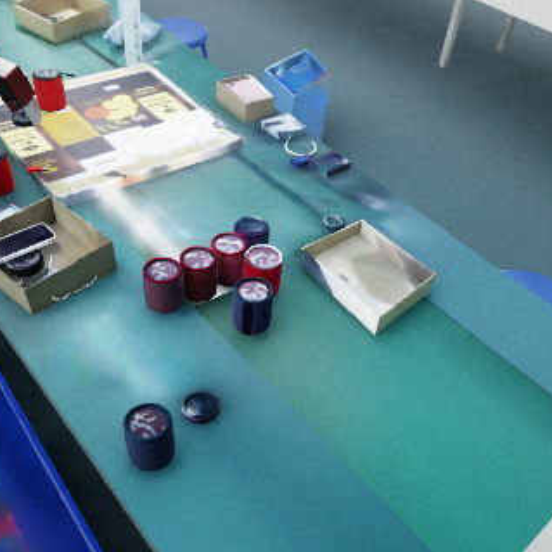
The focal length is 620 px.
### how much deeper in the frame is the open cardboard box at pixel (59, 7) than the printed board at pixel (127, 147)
about 0.69m

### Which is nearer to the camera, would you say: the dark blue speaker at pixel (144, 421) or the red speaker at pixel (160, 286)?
the dark blue speaker

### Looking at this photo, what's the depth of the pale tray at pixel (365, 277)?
about 1.37m

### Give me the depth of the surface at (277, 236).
about 1.47m

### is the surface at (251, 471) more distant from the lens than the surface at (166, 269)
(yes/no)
no

